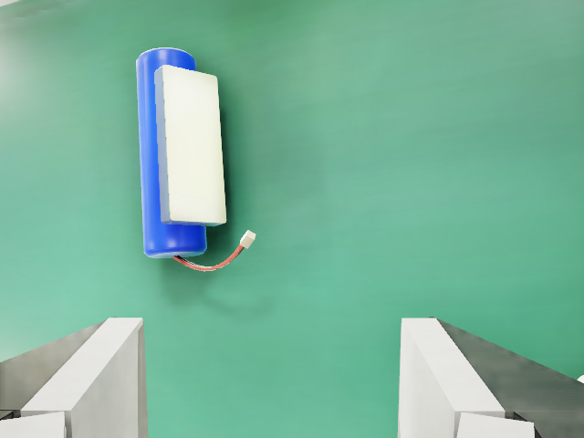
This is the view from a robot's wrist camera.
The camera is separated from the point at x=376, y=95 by 18.6 centimeters.
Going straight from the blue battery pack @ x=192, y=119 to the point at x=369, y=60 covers 5.7 centimeters.
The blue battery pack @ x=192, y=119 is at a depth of 19.0 centimeters.
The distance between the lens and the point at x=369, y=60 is 18.9 centimeters.
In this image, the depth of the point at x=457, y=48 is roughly 17.8 centimeters.
